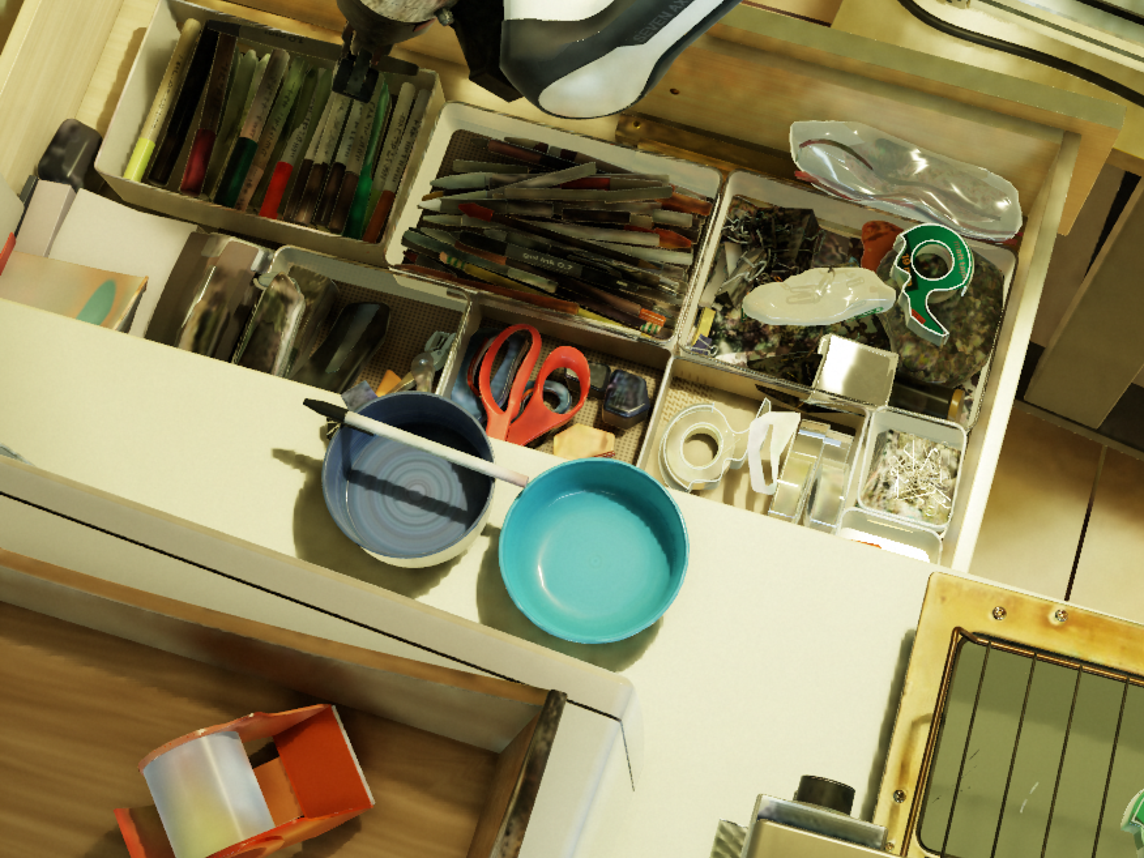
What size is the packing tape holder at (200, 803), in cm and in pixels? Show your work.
True size ~ 10.9 cm
Opposite edges: (124, 839), (351, 745)
Apparent size = sqrt((351 - 124)**2 + (839 - 745)**2) = 246 px
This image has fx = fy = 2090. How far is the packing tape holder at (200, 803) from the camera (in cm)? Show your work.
Distance = focal length * true size / apparent size = 2090 * 10.9 / 246 = 92.6 cm
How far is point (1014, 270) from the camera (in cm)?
154.9
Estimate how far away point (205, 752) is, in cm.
92.3
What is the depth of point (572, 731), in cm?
99.3
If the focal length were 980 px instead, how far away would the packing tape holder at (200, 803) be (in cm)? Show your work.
Distance = focal length * true size / apparent size = 980 * 10.9 / 246 = 43.4 cm
